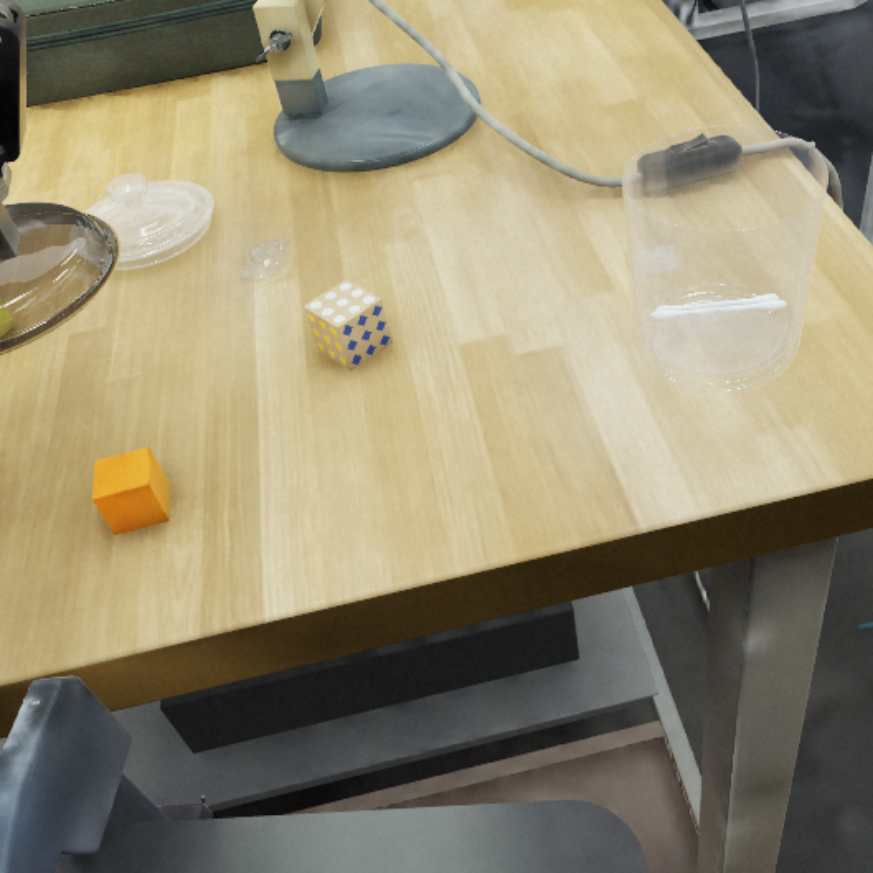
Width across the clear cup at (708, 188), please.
8.1cm
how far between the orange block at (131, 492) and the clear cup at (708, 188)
30.5cm
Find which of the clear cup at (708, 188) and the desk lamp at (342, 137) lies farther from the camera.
the desk lamp
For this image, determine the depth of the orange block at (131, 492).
43.2cm
